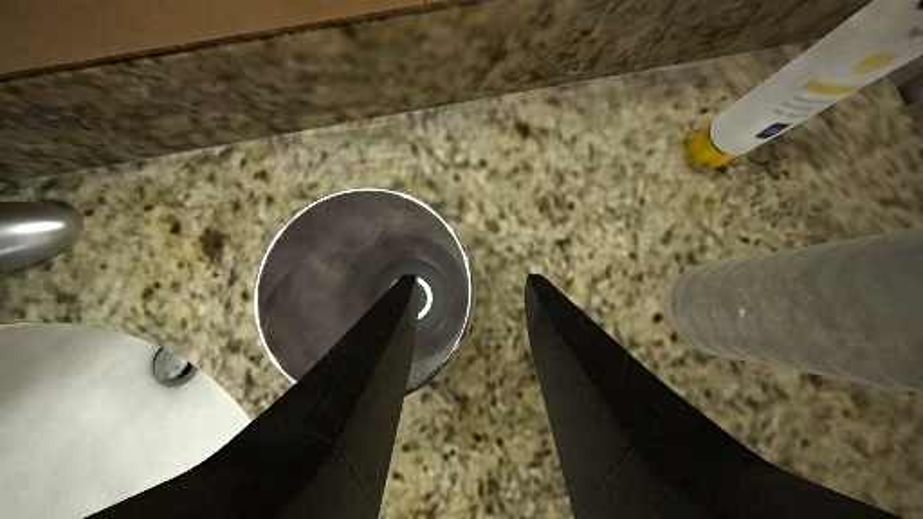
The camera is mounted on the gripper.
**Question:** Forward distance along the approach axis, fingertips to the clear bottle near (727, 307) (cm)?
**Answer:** About 4.6 cm.

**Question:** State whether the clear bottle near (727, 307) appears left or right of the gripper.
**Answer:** Looks like right.

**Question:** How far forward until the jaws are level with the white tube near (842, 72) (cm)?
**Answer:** About 10.2 cm.

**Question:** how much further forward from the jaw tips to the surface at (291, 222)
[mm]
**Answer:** Approx. 29 mm.

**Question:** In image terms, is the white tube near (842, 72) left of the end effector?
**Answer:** No

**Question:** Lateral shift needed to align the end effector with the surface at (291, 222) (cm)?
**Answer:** 6.7 cm left.

